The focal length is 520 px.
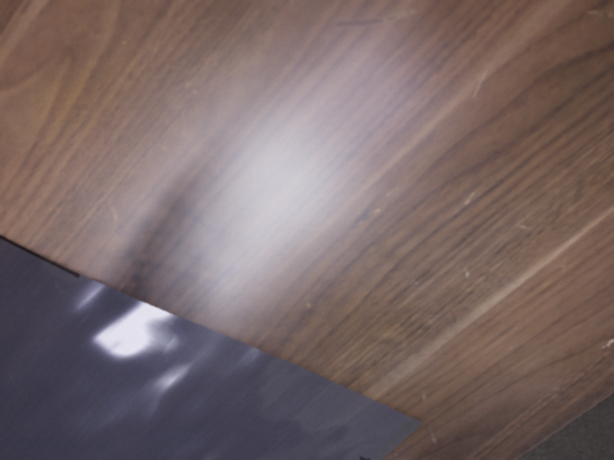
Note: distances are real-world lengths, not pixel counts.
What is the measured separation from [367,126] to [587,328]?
18.6 centimetres

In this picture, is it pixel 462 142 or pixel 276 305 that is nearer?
pixel 462 142

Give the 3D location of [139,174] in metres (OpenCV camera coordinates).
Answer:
(-0.088, -0.029, 0.273)

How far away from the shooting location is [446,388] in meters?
0.329

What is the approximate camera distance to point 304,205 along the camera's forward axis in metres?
0.281

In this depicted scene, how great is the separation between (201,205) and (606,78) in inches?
8.54

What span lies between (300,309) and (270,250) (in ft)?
0.137

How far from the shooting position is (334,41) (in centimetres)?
25.0

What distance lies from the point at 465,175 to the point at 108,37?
0.192 meters

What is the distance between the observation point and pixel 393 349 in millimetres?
317

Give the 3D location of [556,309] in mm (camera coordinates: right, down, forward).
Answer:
(149, 47, 308)

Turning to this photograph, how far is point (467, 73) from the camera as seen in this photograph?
256 millimetres

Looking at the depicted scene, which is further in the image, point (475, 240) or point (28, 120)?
point (475, 240)

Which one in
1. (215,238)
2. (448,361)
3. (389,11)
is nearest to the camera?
(389,11)

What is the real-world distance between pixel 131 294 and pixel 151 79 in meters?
0.123

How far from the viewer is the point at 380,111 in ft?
0.861

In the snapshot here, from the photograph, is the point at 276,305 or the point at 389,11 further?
the point at 276,305

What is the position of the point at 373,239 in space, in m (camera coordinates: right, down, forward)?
(0.037, 0.005, 0.289)

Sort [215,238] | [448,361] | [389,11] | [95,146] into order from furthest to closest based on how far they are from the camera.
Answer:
[448,361]
[215,238]
[95,146]
[389,11]

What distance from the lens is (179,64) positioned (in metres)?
0.252

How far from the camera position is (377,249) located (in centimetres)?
29.2

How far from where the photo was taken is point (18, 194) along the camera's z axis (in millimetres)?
276

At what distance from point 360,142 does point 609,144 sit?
5.15 inches
